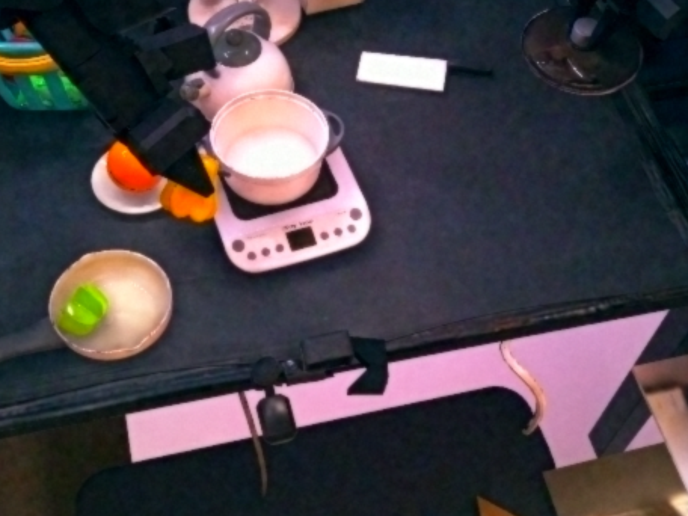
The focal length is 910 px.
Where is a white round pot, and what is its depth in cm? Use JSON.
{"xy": [252, 156], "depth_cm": 96.6}
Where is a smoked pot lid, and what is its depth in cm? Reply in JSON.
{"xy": [578, 65], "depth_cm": 86.2}
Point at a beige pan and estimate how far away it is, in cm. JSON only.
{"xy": [145, 288], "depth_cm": 91.5}
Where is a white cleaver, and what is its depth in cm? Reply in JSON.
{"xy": [393, 64], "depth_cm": 108.9}
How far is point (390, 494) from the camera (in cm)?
104.5
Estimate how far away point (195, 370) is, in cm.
87.4
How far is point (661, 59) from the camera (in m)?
1.115
